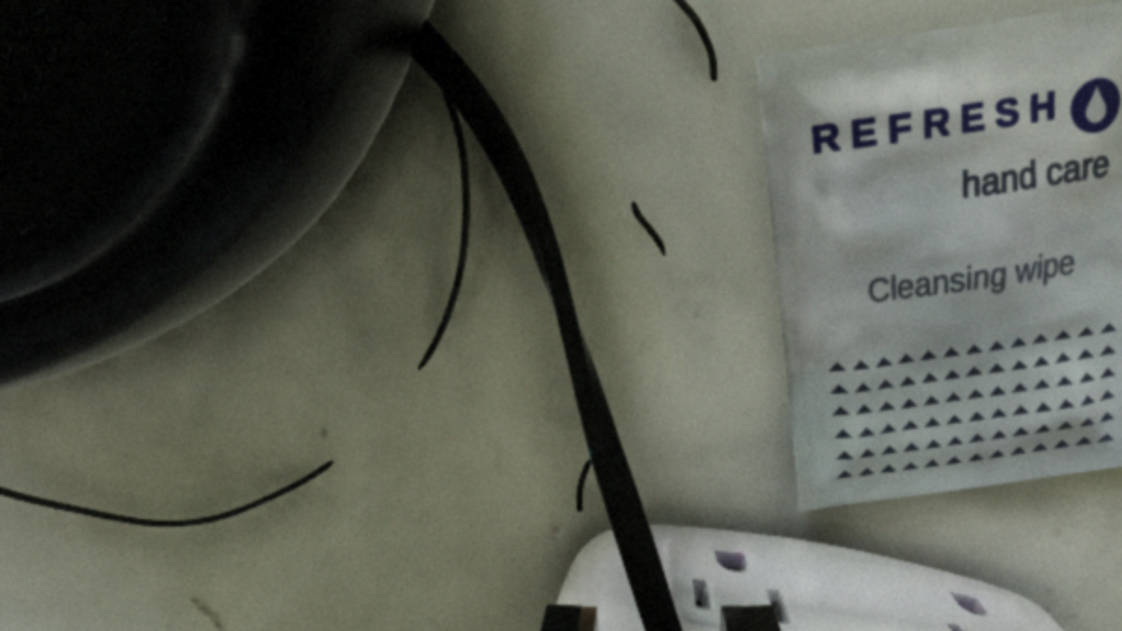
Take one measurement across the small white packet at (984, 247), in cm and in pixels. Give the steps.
Actual size: about 8.0 cm
Edge pixels: (963, 26), (1008, 483)
Size in pixels = sqrt((1008 - 963)^2 + (483 - 26)^2) = 459 px
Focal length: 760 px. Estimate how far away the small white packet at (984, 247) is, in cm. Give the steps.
Distance = focal length * actual size / size in pixels = 760 * 8.0 / 459 = 13.2 cm
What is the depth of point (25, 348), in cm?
9.8
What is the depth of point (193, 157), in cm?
8.6
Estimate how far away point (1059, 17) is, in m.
0.120
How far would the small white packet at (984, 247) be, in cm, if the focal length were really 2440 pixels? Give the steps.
Distance = focal length * actual size / size in pixels = 2440 * 8.0 / 459 = 42.5 cm
